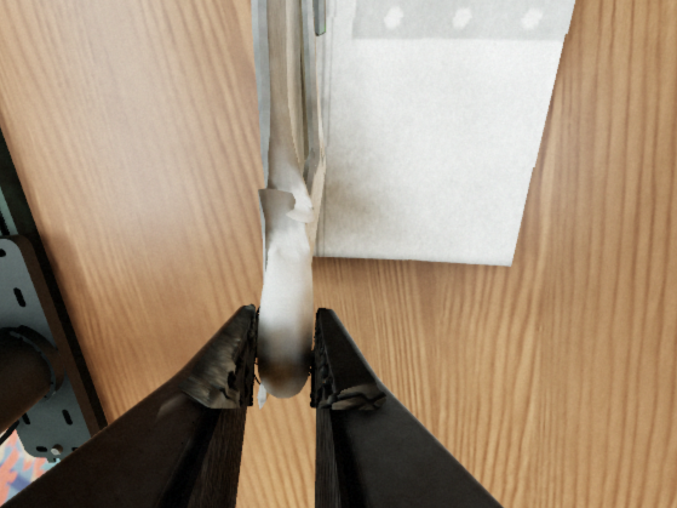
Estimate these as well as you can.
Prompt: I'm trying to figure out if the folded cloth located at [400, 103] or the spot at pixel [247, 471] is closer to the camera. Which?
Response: The folded cloth located at [400, 103] sits closer.

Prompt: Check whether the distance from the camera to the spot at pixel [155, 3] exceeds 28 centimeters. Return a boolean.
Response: false

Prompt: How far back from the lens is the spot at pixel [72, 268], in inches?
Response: 10.5 inches.

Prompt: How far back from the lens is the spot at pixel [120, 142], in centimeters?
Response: It's 23.2 centimeters away.

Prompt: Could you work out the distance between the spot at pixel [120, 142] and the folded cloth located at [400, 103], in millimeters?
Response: Around 187 millimeters, point to point.

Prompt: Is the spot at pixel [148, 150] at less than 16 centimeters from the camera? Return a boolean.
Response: false

